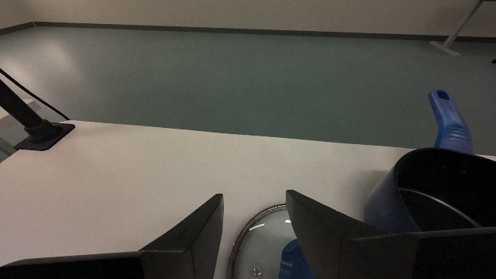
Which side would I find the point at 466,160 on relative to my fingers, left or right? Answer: I'd say right.
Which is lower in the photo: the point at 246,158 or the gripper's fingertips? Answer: In the photo, the gripper's fingertips appear lower than the point at 246,158.
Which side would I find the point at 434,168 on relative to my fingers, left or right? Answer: I'd say right.
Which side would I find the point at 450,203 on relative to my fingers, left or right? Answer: I'd say right.
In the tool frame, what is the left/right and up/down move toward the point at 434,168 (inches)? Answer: It's 10.1 inches right and 1.1 inches down in the gripper's frame.
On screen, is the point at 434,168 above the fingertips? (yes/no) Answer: Yes.
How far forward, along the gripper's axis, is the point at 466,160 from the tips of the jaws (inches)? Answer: Something like 3.8 inches.
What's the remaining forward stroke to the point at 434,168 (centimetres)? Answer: About 11.6 centimetres.
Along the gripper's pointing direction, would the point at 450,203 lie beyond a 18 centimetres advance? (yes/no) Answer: No.
